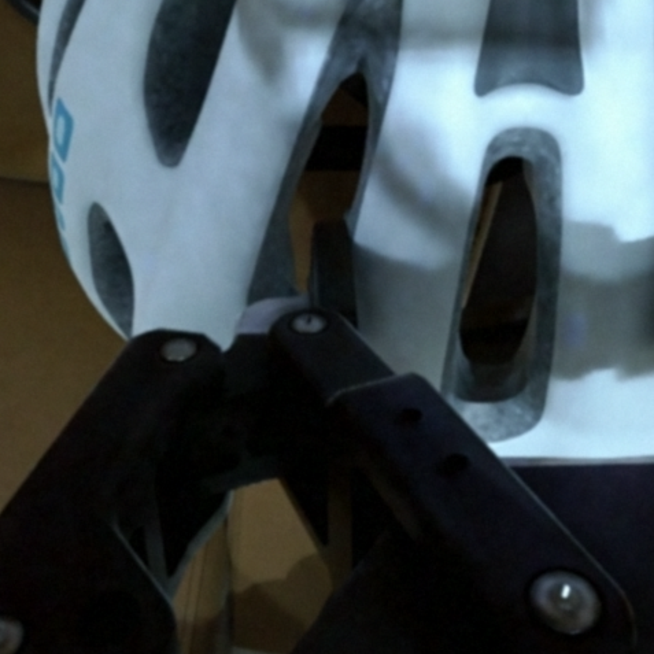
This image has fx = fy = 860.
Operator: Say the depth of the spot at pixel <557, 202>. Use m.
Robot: 0.147 meters.
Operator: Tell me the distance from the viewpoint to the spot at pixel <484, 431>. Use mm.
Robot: 188 millimeters.
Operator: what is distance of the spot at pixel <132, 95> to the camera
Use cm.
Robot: 15.5 centimeters.
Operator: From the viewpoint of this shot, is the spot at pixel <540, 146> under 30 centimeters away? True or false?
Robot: True.
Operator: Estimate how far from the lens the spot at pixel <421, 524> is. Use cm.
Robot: 8.5 centimeters.
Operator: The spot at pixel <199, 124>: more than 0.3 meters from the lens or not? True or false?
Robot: False.
